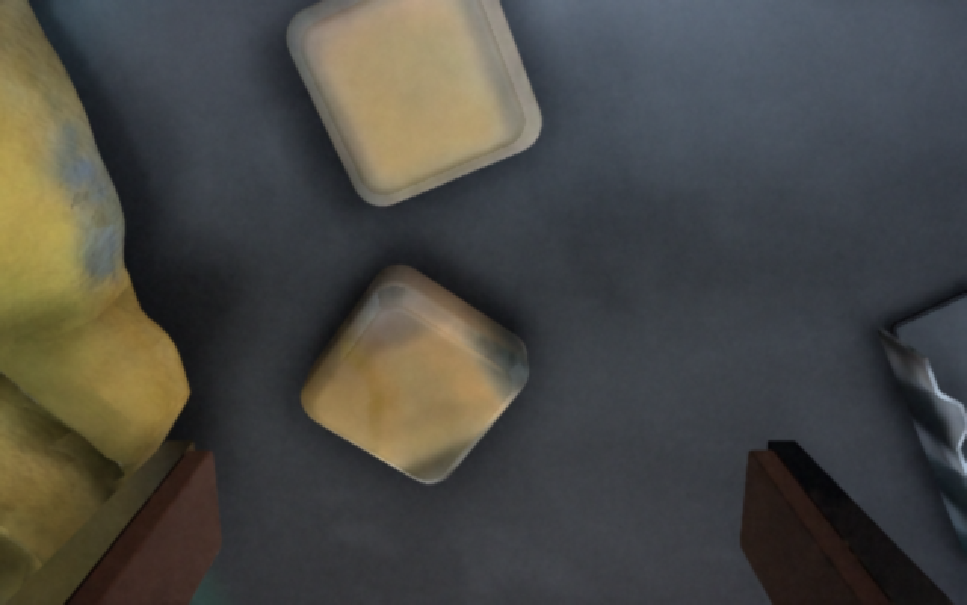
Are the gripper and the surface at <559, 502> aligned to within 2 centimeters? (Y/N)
N
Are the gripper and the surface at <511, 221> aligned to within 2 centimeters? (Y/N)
N
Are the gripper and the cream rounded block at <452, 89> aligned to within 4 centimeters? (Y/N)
N
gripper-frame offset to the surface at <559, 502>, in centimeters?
The gripper should go 1.7 centimeters right, 3.1 centimeters down and 5.4 centimeters forward.
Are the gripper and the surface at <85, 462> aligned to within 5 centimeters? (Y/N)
N
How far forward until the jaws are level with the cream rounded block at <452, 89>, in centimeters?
I'd say 3.0 centimeters.
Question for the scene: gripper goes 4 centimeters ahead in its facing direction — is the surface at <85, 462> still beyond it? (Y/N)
N
